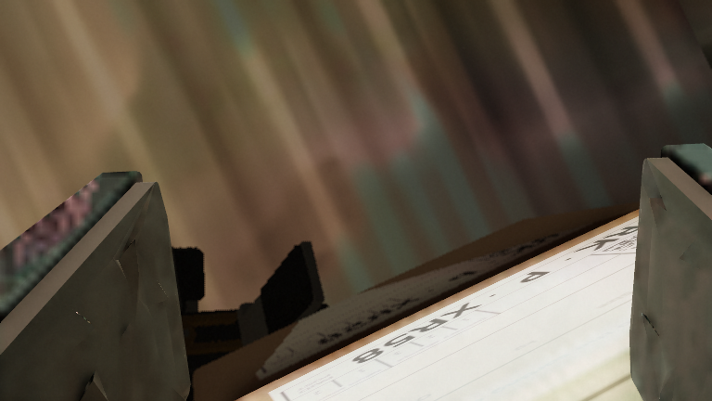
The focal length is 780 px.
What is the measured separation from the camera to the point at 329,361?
174mm

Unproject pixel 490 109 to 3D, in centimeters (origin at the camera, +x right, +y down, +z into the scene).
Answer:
(3.4, -2.3, 19.7)

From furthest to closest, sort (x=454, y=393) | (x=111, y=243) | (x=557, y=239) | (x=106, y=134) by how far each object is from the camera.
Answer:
(x=557, y=239) > (x=106, y=134) > (x=454, y=393) > (x=111, y=243)

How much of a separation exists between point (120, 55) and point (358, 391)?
0.096 m

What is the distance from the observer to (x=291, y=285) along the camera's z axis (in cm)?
18.2

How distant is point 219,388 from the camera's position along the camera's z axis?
0.177m

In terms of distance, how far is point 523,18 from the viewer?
202 millimetres

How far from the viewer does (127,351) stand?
64 mm

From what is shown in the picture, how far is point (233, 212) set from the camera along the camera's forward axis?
0.594ft

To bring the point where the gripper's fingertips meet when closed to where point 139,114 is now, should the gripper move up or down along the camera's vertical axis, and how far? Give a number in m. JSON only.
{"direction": "up", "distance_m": 0.028}

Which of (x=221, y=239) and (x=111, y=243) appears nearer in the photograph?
(x=111, y=243)

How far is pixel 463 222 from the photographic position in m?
0.193

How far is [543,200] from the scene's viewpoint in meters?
0.198

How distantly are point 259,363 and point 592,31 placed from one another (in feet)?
0.397

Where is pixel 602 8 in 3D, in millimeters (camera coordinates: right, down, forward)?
(65, -51, 207)

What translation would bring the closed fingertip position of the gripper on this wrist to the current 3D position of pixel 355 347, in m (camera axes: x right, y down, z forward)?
(-0.005, 0.025, 0.098)

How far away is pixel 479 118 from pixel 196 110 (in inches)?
2.76

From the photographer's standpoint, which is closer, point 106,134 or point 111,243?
point 111,243

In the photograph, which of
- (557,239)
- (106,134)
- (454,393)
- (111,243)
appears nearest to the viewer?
(111,243)

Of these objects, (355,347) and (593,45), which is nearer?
(355,347)

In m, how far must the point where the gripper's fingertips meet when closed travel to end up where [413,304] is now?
0.111

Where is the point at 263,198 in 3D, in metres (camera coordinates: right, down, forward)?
(-0.022, -0.001, 0.183)

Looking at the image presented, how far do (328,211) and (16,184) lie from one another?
70mm

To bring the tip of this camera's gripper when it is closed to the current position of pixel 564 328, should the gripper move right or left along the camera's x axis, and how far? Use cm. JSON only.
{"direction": "right", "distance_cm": 2.7}

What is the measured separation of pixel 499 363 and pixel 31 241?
7.6 cm

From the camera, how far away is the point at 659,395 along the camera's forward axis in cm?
7.2

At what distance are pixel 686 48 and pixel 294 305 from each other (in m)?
0.127
